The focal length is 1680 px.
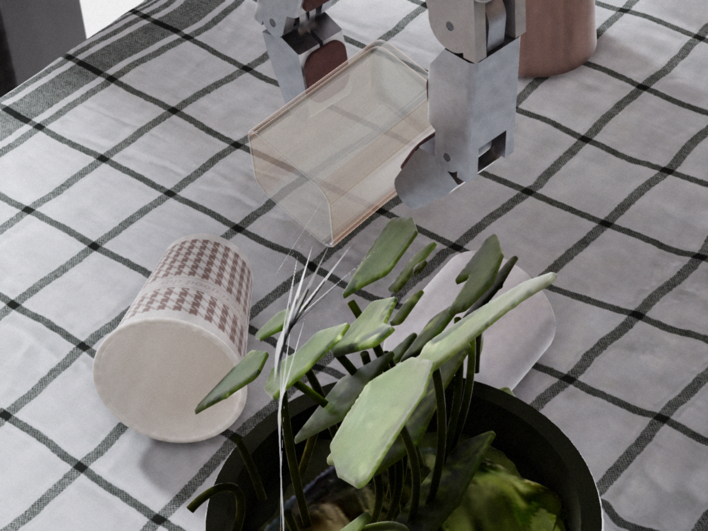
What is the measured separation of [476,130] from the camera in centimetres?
83.0

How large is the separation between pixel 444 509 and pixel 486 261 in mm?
104

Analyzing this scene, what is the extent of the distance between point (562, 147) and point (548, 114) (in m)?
0.03

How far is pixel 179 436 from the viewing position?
831 mm

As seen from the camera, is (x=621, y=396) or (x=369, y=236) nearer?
(x=621, y=396)

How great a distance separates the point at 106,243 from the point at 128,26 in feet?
0.71

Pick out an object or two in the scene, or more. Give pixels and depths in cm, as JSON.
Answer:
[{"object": "grey cloth", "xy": [281, 340], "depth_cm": 37.9}, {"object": "patterned paper cup", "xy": [201, 331], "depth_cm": 79.0}]

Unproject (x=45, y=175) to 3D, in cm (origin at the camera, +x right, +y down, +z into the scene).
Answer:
(-18.3, -5.4, 99.7)

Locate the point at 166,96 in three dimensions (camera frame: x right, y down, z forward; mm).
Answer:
(-117, -105, 1047)

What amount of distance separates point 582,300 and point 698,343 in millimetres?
66

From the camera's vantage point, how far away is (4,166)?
1005mm

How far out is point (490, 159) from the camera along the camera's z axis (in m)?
0.87

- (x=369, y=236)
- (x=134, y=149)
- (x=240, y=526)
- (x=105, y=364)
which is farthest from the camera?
(x=134, y=149)

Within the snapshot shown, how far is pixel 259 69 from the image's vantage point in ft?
3.50

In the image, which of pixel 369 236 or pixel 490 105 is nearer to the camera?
pixel 490 105

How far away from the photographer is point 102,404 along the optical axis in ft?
2.81

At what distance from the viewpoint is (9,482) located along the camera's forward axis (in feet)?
2.69

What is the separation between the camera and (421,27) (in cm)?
109.3
